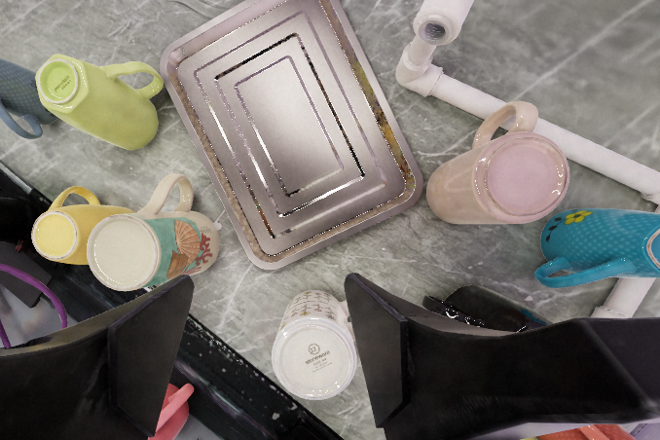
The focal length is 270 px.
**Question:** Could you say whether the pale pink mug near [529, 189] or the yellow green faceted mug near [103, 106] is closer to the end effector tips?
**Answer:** the pale pink mug

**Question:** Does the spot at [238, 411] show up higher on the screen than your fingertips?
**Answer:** no

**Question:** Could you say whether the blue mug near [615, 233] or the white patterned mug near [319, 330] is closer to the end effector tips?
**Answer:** the white patterned mug

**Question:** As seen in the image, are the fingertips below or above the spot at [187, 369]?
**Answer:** above

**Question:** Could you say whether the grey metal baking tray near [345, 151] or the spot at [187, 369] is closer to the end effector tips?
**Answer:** the grey metal baking tray near [345, 151]

